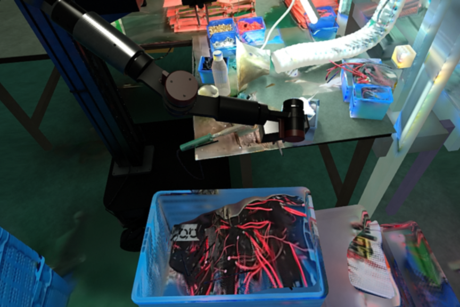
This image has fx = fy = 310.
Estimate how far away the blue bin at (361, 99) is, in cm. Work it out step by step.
Real size ≈ 14.0 cm
Opposite edges: (350, 100), (390, 103)
Apparent size = √((390 − 350)² + (103 − 100)²) = 40 px
Distance = focal length × real size ÷ apparent size = 310 × 14.0 ÷ 40 = 108.5 cm
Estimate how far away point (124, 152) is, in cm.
141.9
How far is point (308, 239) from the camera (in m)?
1.036
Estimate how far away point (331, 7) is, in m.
1.451
